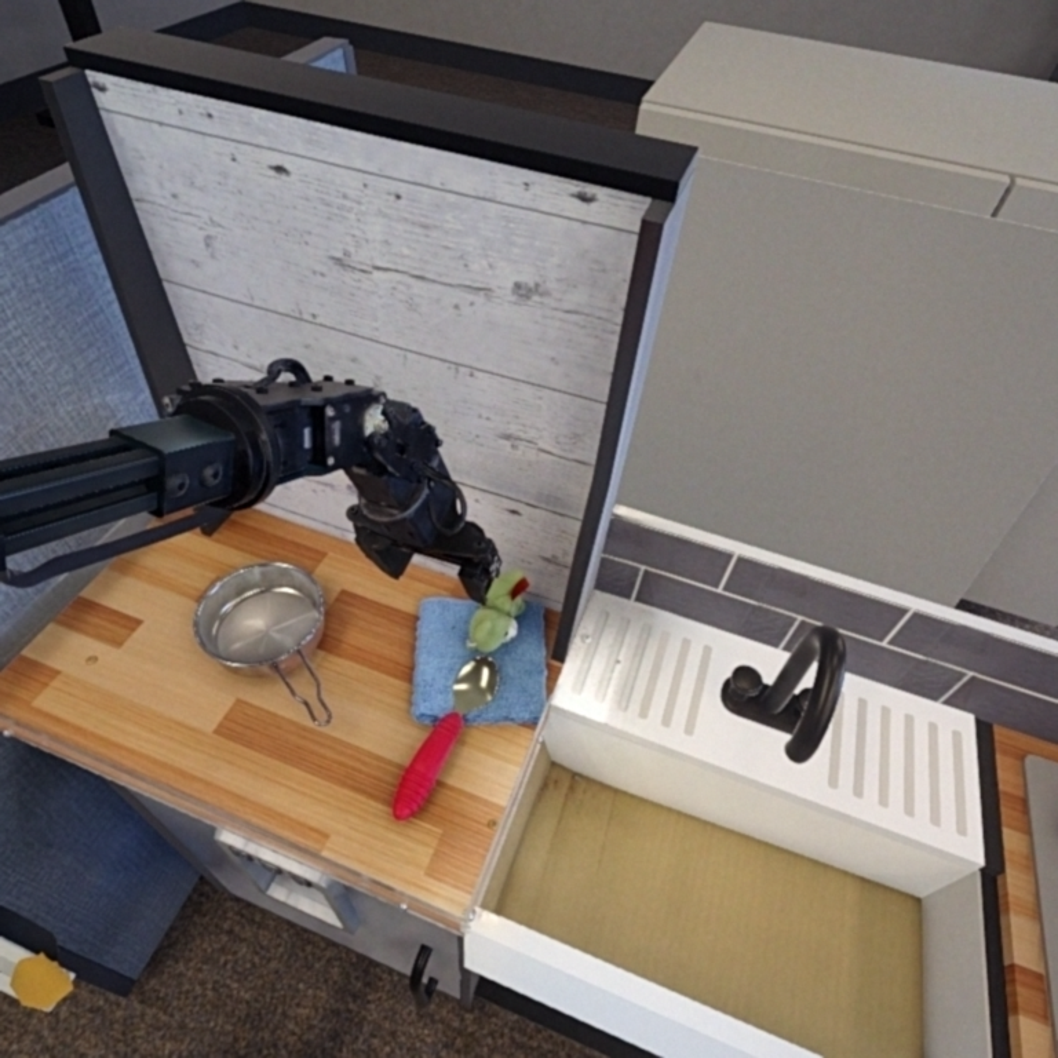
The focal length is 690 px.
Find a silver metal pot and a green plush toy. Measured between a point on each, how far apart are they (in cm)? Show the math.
Silver metal pot: at (229, 627), depth ~ 55.8 cm
Green plush toy: at (491, 633), depth ~ 52.1 cm
Difference across the image ~ 21.3 cm
Depth difference = 55.8 - 52.1 = 3.7 cm
Total distance = sqrt(difference across the image**2 + depth difference**2) = sqrt(21.3**2 + 3.7**2) = 21.6 cm
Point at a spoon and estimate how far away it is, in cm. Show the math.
Pixel: (485, 674)
Edges: (399, 821), (491, 658)
Span in the image = sqrt((491 - 399)**2 + (821 - 658)**2) = 187 px
Actual span ~ 13.2 cm
Depth = focal length * actual span / span in the image = 690 * 13.2 / 187 = 48.7 cm
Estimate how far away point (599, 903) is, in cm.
53.9
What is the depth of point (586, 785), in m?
0.60
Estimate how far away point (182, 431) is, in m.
0.24
